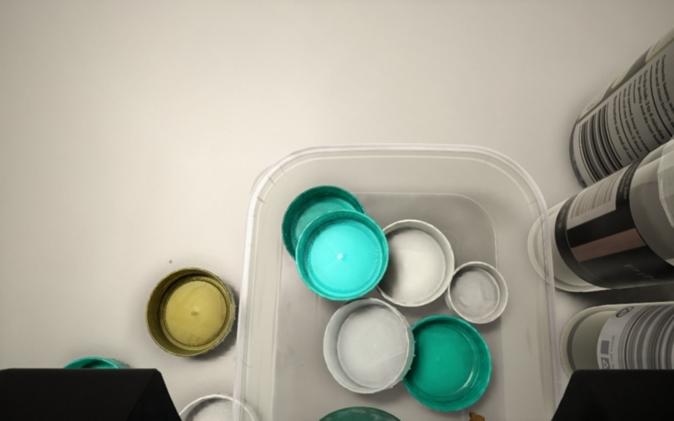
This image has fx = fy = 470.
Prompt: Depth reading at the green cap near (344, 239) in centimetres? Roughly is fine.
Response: Its depth is about 22 cm.

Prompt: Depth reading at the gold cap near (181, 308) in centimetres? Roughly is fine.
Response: Its depth is about 23 cm.

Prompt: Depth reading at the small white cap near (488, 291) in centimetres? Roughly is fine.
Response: Its depth is about 22 cm.

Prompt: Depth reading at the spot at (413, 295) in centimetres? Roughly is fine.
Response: Its depth is about 22 cm.

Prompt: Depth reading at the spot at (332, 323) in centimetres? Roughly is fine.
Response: Its depth is about 21 cm.

